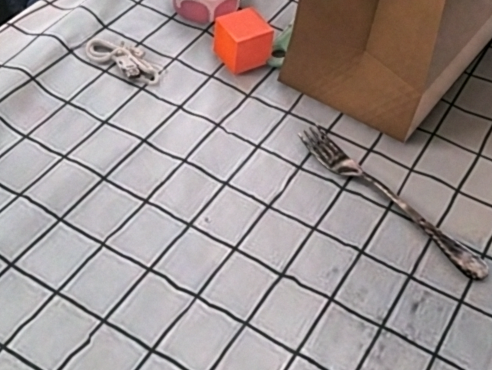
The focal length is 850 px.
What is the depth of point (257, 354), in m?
0.54
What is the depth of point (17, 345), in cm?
52.1
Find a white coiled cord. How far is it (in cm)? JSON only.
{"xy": [134, 60], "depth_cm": 72.0}
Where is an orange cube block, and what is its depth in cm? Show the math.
Location: (244, 51)
Edge pixels: (234, 12), (252, 67)
Span in pixels = √((252 - 234)² + (67 - 12)²) = 58 px
Real span ≈ 5.1 cm
Depth = focal length × real span / span in pixels = 850 × 5.1 / 58 = 74.7 cm
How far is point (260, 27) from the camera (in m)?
0.73
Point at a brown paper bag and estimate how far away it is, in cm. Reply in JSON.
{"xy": [374, 39], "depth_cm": 67.4}
